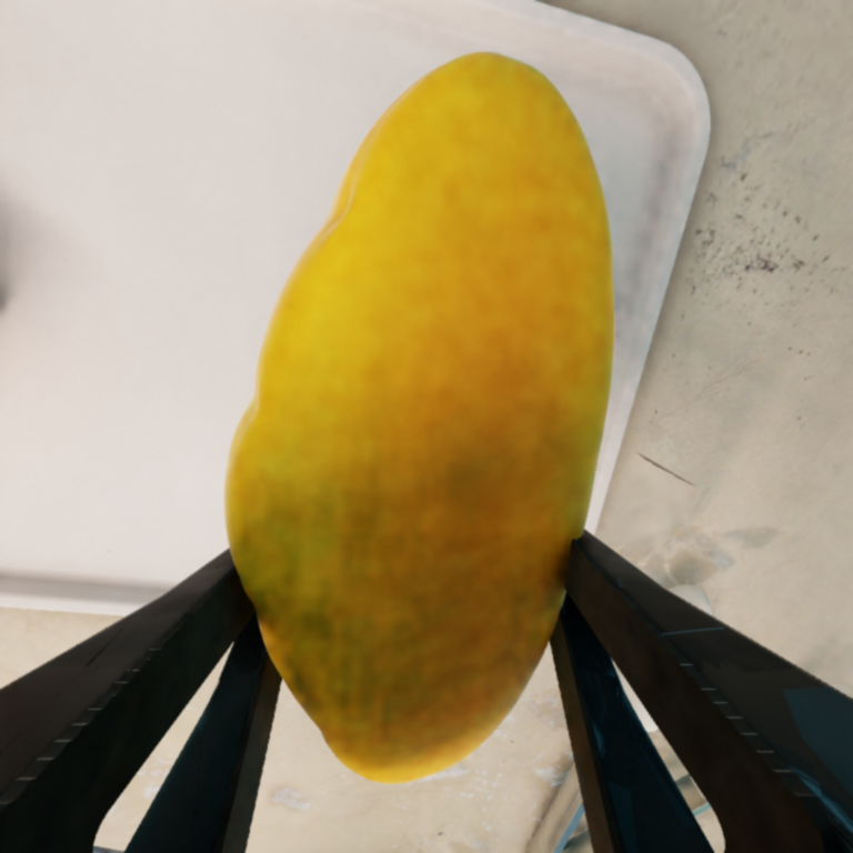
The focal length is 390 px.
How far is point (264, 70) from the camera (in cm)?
14.3
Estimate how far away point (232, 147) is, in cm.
14.7
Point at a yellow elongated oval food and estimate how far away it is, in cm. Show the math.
Pixel: (469, 449)
Opposite edges: (332, 751), (527, 64)
Size in pixels = √((527 − 332)² + (751 − 64)²) = 714 px
Physical size ≈ 10.4 cm
Distance = focal length × physical size / size in pixels = 390 × 10.4 / 714 = 5.7 cm
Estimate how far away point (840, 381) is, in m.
0.20
